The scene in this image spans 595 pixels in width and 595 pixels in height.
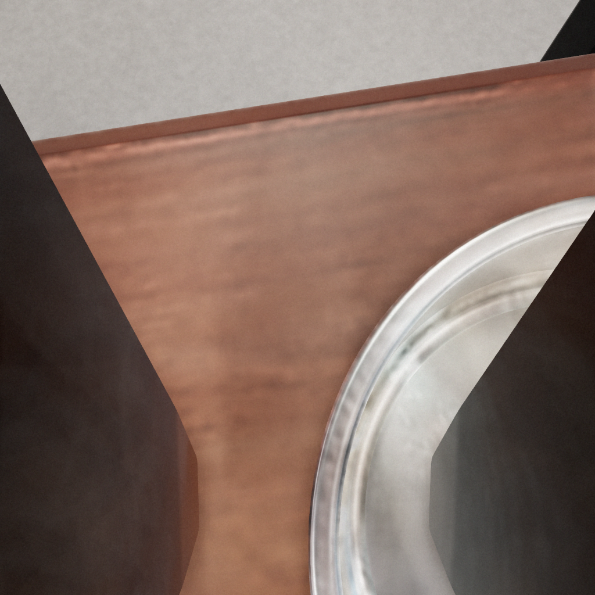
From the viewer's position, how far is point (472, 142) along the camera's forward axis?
0.125 m

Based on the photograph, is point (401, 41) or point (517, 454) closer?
point (517, 454)

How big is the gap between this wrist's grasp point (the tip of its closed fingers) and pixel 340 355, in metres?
0.028

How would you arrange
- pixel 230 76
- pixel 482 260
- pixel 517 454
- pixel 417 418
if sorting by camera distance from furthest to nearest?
1. pixel 230 76
2. pixel 417 418
3. pixel 482 260
4. pixel 517 454

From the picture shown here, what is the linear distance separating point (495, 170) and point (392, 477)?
0.063m

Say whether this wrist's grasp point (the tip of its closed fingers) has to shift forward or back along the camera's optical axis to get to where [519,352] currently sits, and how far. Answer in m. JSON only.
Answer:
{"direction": "back", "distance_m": 0.035}

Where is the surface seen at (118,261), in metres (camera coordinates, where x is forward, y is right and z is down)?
(0.118, -0.034, -0.007)

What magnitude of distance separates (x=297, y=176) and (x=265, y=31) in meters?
0.802

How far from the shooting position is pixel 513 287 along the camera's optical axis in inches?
4.55

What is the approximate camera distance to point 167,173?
123mm

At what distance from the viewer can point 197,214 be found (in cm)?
12.1

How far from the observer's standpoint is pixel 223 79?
2.727 feet

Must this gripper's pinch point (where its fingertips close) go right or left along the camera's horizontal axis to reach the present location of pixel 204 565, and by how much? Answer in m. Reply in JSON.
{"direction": "left", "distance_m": 0.018}

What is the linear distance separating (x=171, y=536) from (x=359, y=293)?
0.192 feet

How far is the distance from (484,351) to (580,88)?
0.195ft

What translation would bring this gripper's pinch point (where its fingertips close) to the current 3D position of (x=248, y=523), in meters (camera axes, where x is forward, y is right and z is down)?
(0.014, -0.011, 0.010)

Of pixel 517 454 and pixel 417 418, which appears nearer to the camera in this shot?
pixel 517 454

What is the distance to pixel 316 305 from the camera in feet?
0.383

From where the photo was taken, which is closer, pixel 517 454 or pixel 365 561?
pixel 517 454

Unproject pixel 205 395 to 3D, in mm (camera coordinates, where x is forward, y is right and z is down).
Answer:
(113, -17, 18)

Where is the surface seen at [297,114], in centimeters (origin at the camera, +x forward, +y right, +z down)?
(12.6, 0.0, -3.7)

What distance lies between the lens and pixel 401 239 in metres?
0.120

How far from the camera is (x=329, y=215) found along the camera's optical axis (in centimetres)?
12.1

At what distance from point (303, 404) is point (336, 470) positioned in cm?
3.2

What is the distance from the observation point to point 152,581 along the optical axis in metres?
0.067

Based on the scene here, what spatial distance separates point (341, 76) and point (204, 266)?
777mm

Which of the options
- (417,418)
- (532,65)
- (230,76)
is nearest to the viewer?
(417,418)
